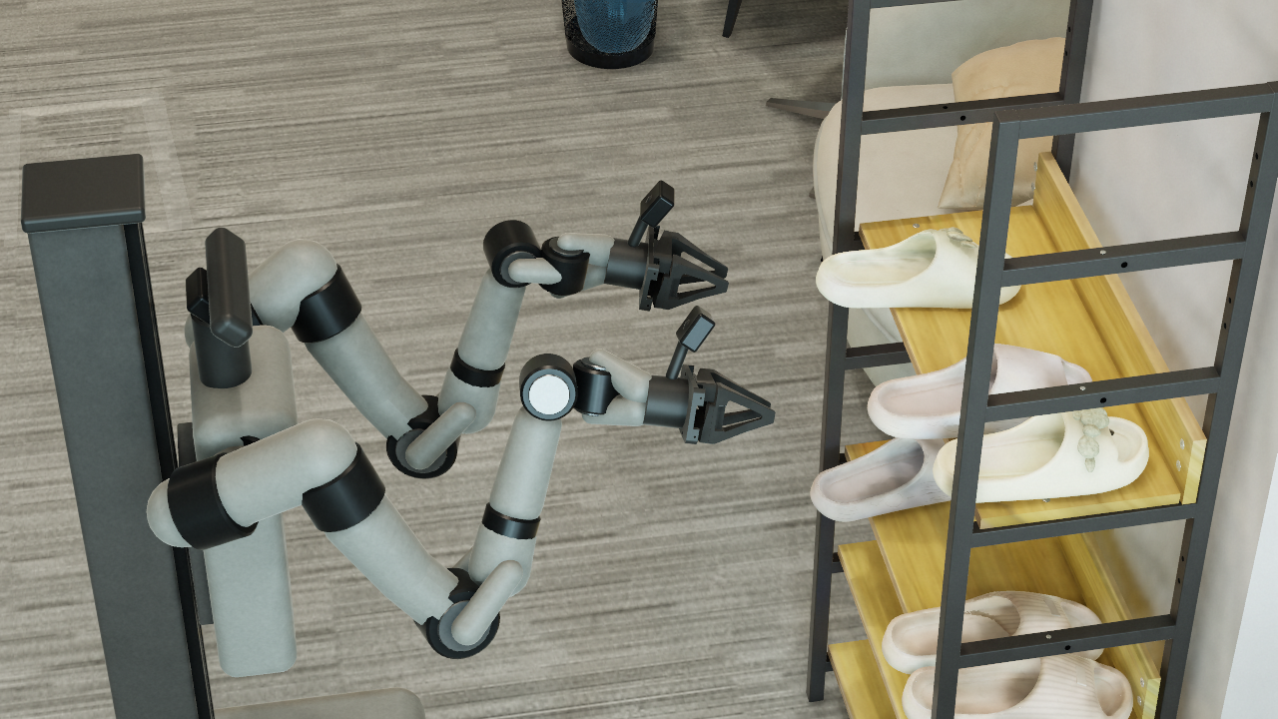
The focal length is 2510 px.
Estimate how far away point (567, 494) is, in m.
4.123
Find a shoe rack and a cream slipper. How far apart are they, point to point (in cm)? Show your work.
Shoe rack: pixel (1055, 308), depth: about 311.6 cm
Cream slipper: pixel (947, 265), depth: about 307.3 cm
Difference in the image plane: about 14.9 cm
Depth difference = 311.6 - 307.3 = 4.3 cm
Total distance = sqrt(difference in the image plane^2 + depth difference^2) = sqrt(14.9^2 + 4.3^2) = 15.5 cm
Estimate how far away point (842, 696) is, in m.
3.770
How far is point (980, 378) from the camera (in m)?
2.668
